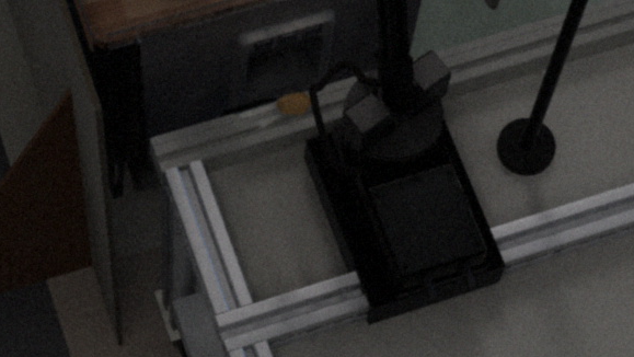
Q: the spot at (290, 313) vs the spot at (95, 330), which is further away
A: spot at (95, 330)
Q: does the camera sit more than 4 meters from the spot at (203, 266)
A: no
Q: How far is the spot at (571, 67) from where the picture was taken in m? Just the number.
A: 2.41
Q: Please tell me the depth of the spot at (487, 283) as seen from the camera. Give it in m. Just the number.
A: 2.30
